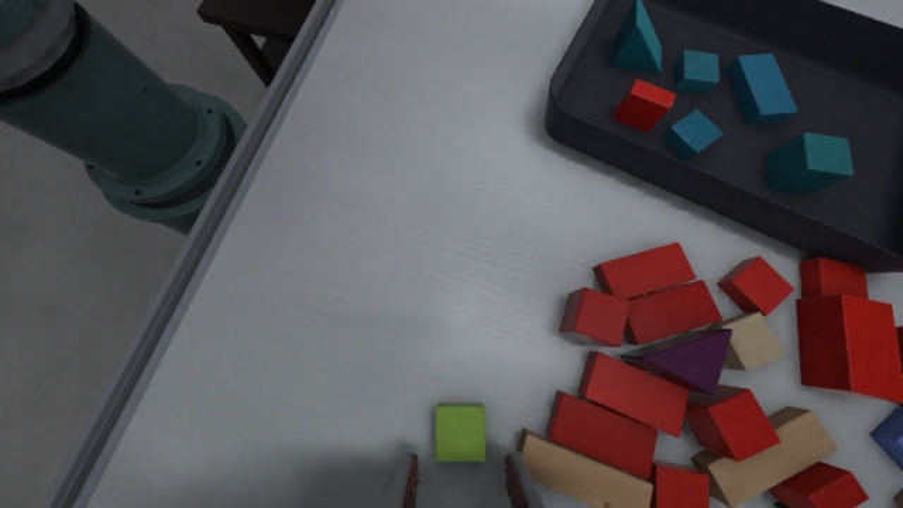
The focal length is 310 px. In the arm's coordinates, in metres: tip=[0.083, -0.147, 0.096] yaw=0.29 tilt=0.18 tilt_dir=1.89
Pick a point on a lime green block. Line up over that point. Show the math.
Lime green block: at (452, 419)
Where the gripper would land: (461, 459)
Gap right in the image ≈ -0.005 m
Gap up in the image ≈ 0.020 m
Image right, in the arm's axes = (cos(yaw), sin(yaw)) = (cos(0.29), sin(0.29)) = (0.958, 0.286)
Image up, in the arm's axes = (-sin(yaw), cos(yaw)) = (-0.286, 0.958)
Move = gap right · image right + gap up · image up = -0.005 · (0.958, 0.286) + 0.020 · (-0.286, 0.958) = (-0.011, 0.018) m
Goal = tip + move = (0.083, -0.147) + (-0.011, 0.018) = (0.072, -0.129) m
Distance to move = √((-0.011)² + 0.018²) = 0.021 m
Lined up before moving (within 0.02 m)? 0.021 ≥ 0.02, so no
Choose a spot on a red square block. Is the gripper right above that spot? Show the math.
Red square block: at (745, 282)
Where the gripper would land: (461, 459)
Gap right in the image ≈ 0.192 m
Gap up in the image ≈ 0.104 m
Image right, in the arm's axes = (cos(yaw), sin(yaw)) = (cos(0.29), sin(0.29)) = (0.958, 0.286)
Image up, in the arm's axes = (-sin(yaw), cos(yaw)) = (-0.286, 0.958)
Move = gap right · image right + gap up · image up = 0.192 · (0.958, 0.286) + 0.104 · (-0.286, 0.958) = (0.154, 0.155) m
Goal = tip + move = (0.083, -0.147) + (0.154, 0.155) = (0.237, 0.008) m
Distance to move = √(0.154² + 0.155²) = 0.218 m
Lined up (within 0.02 m)? 0.218 ≥ 0.02, so no
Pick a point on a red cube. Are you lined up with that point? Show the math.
Red cube: at (589, 313)
Where the gripper would land: (461, 459)
Gap right in the image ≈ 0.079 m
Gap up in the image ≈ 0.082 m
Image right, in the arm's axes = (cos(yaw), sin(yaw)) = (cos(0.29), sin(0.29)) = (0.958, 0.286)
Image up, in the arm's axes = (-sin(yaw), cos(yaw)) = (-0.286, 0.958)
Move = gap right · image right + gap up · image up = 0.079 · (0.958, 0.286) + 0.082 · (-0.286, 0.958) = (0.052, 0.101) m
Goal = tip + move = (0.083, -0.147) + (0.052, 0.101) = (0.135, -0.046) m
Distance to move = √(0.052² + 0.101²) = 0.114 m
Lined up (within 0.02 m)? 0.114 ≥ 0.02, so no
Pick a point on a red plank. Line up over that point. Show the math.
Red plank: at (611, 377)
Where the gripper would land: (461, 459)
Gap right in the image ≈ 0.094 m
Gap up in the image ≈ 0.044 m
Image right, in the arm's axes = (cos(yaw), sin(yaw)) = (cos(0.29), sin(0.29)) = (0.958, 0.286)
Image up, in the arm's axes = (-sin(yaw), cos(yaw)) = (-0.286, 0.958)
Move = gap right · image right + gap up · image up = 0.094 · (0.958, 0.286) + 0.044 · (-0.286, 0.958) = (0.077, 0.069) m
Goal = tip + move = (0.083, -0.147) + (0.077, 0.069) = (0.160, -0.078) m
Distance to move = √(0.077² + 0.069²) = 0.103 m
Lined up before moving (within 0.02 m)? 0.103 ≥ 0.02, so no
